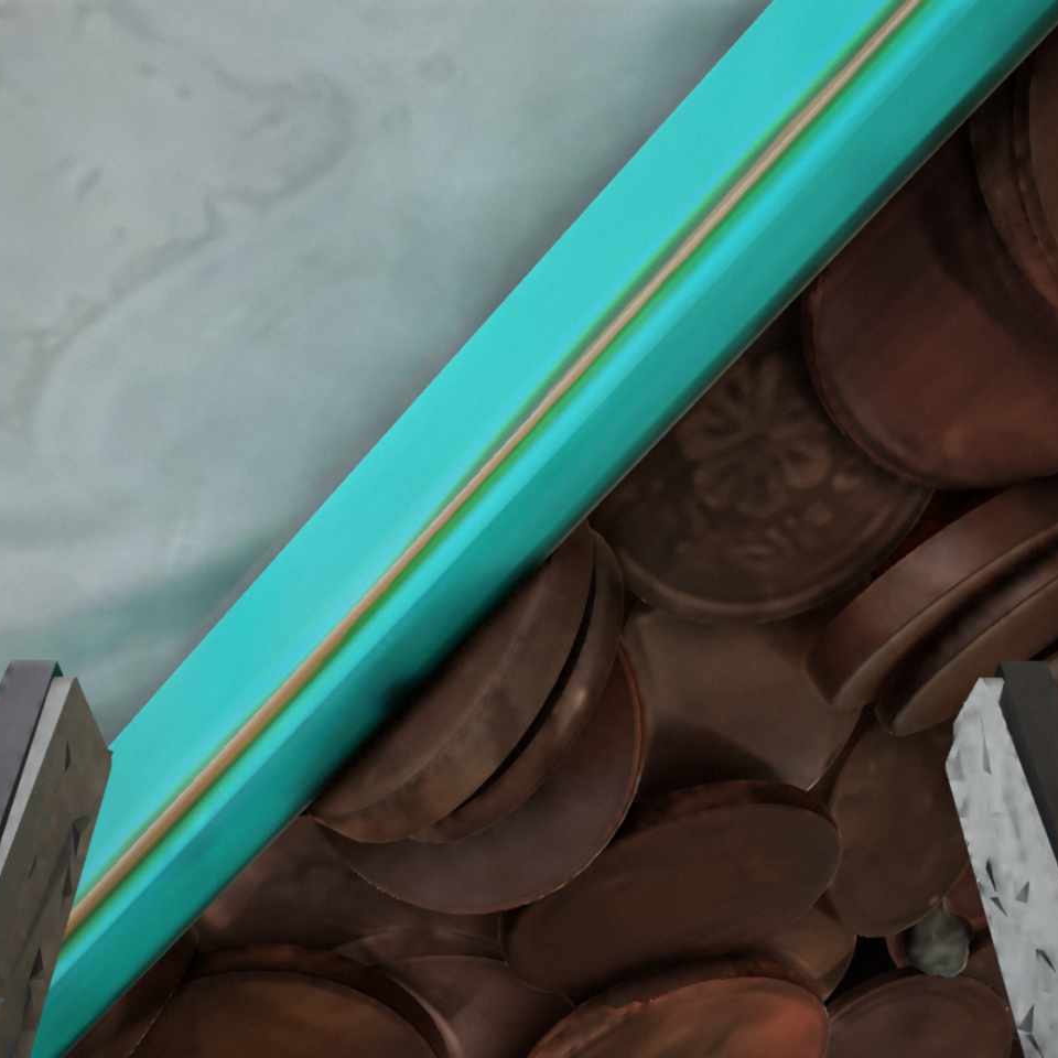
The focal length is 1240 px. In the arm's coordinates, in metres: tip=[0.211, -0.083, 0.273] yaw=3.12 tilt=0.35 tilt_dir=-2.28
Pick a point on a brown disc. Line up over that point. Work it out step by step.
Brown disc: at (1049, 576)
Where the gripper would land: (349, 226)
Error right in the picture ≈ 0.129 m
Error up in the picture ≈ -0.055 m
Picture right, in the arm's axes = (cos(yaw), sin(yaw)) = (cos(3.12), sin(3.12)) = (-1.000, 0.022)
Picture up, in the arm's axes = (-sin(yaw), cos(yaw)) = (-0.022, -1.000)
Move = error right · picture right + error up · picture up = 0.129 · (-1.000, 0.022) + (-0.055) · (-0.022, -1.000) = (-0.128, 0.058) m
New position = tip + move = (0.211, -0.083) + (-0.128, 0.058) = (0.083, -0.025) m
Length of the move = √((-0.128)² + 0.058²) = 0.141 m
Already lined up (within 0.02 m)? 0.141 ≥ 0.02, so no
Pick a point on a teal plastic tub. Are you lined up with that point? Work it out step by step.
Teal plastic tub: at (770, 198)
Where the gripper would land: (349, 226)
Error right in the picture ≈ 0.054 m
Error up in the picture ≈ 0.028 m
Picture right, in the arm's axes = (cos(yaw), sin(yaw)) = (cos(3.12), sin(3.12)) = (-1.000, 0.022)
Picture up, in the arm's axes = (-sin(yaw), cos(yaw)) = (-0.022, -1.000)
Move = error right · picture right + error up · picture up = 0.054 · (-1.000, 0.022) + 0.028 · (-0.022, -1.000) = (-0.055, -0.027) m
New position = tip + move = (0.211, -0.083) + (-0.055, -0.027) = (0.156, -0.110) m
Length of the move = √((-0.055)² + (-0.027)²) = 0.061 m
Lined up (within 0.02 m)? 0.061 ≥ 0.02, so no
